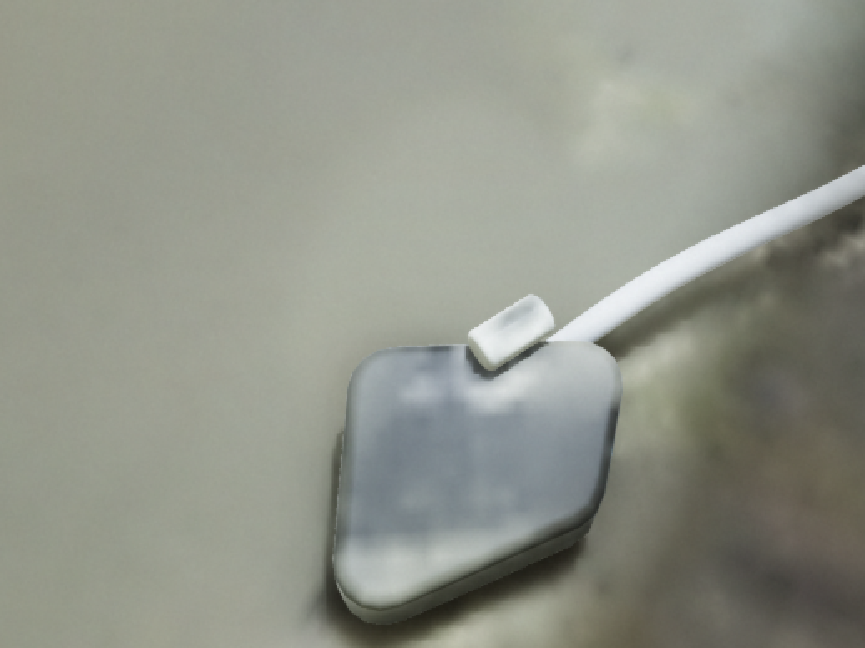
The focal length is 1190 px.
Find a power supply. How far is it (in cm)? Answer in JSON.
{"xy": [426, 436], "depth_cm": 30.2}
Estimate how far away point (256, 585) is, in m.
0.30
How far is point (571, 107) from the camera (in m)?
0.39
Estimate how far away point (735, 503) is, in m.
0.33
